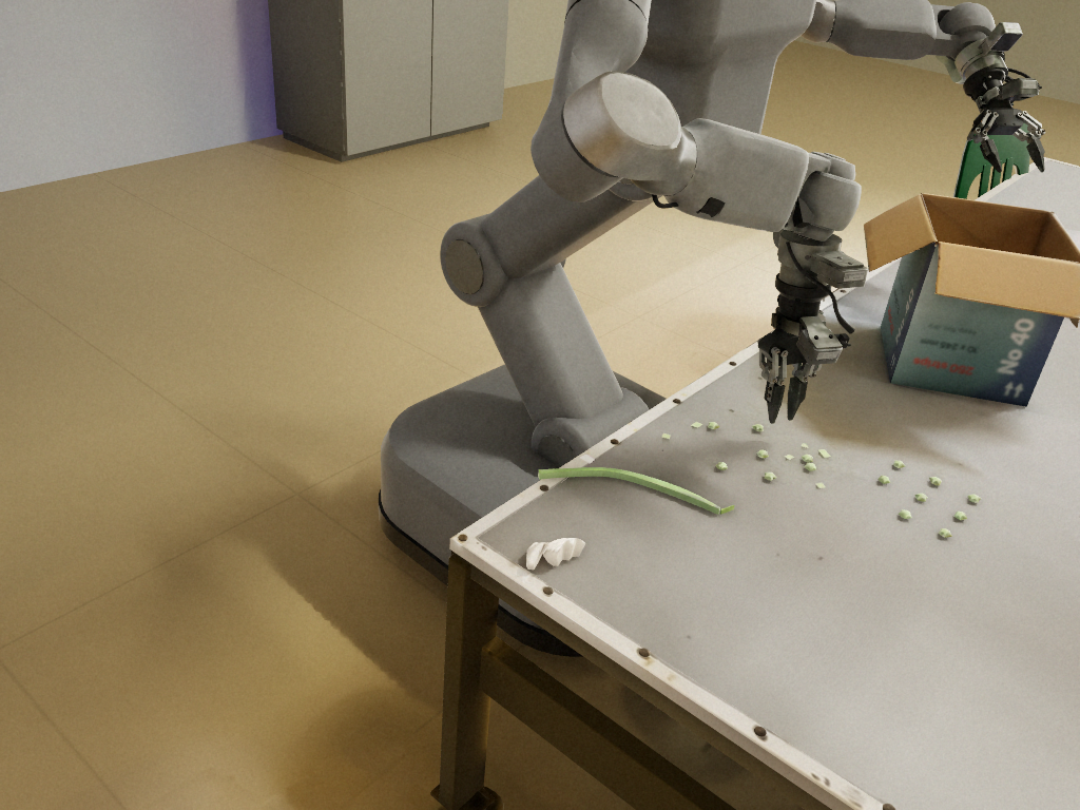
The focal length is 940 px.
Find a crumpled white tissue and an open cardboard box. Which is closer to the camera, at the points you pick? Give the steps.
Crumpled white tissue: pixel (552, 554), depth ≈ 102.7 cm
Open cardboard box: pixel (982, 288), depth ≈ 127.8 cm
Comparison: 102.7 < 127.8
Answer: crumpled white tissue
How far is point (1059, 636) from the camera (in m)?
1.011
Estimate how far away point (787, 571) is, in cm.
106.6
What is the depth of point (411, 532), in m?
1.734
